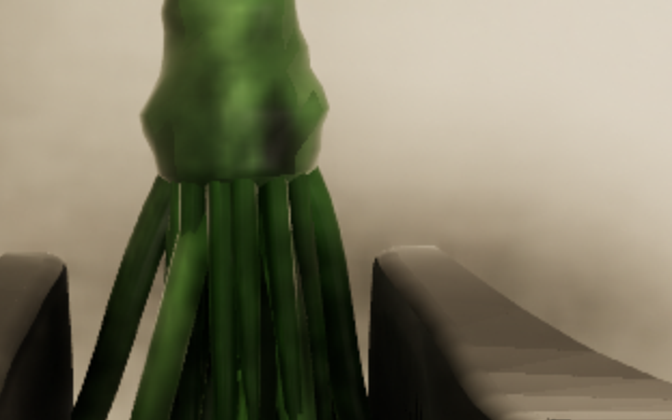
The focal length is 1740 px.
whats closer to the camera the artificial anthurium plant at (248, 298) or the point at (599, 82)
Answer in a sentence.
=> The closer one is the artificial anthurium plant at (248, 298).
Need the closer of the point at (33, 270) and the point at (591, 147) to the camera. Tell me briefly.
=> Looks like the point at (33, 270).
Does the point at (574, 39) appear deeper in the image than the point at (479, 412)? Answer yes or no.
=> Yes
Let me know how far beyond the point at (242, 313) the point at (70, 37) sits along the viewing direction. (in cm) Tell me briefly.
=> 7.0 centimeters farther.
